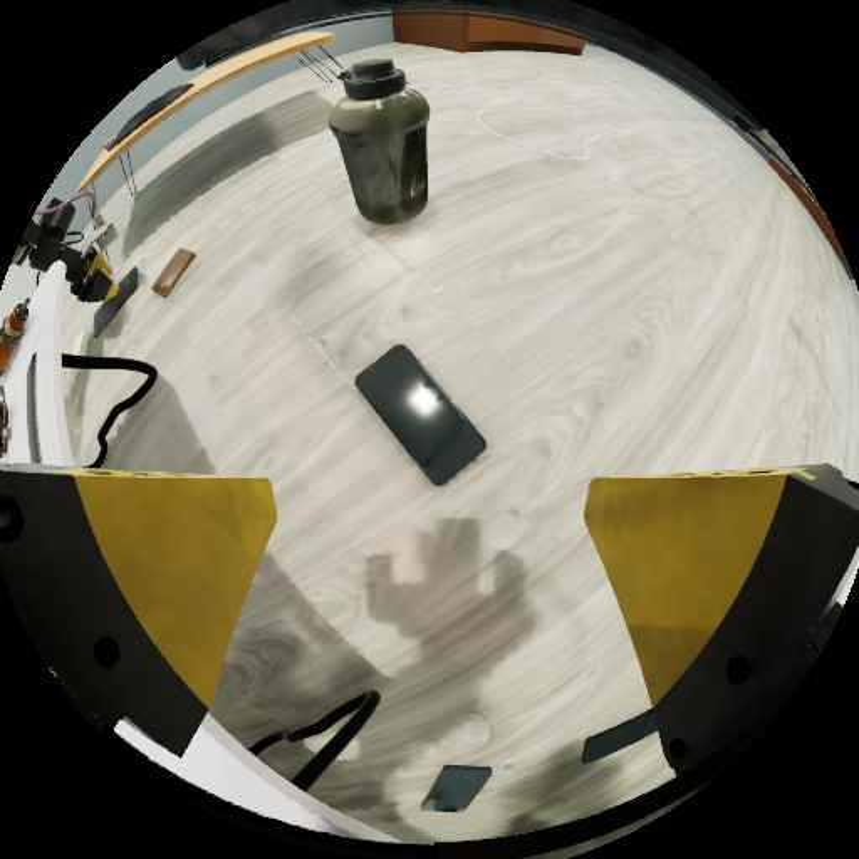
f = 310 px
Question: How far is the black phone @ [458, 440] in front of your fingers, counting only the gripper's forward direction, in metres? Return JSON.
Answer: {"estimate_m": 0.224}

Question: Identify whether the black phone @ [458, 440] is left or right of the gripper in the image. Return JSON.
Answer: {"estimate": "right"}

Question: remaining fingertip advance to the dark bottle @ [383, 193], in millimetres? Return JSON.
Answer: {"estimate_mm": 287}

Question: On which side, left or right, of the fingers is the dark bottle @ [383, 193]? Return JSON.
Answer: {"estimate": "left"}

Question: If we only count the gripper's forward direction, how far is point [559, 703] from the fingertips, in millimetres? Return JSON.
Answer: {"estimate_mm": 96}

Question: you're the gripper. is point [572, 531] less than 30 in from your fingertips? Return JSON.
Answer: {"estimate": true}

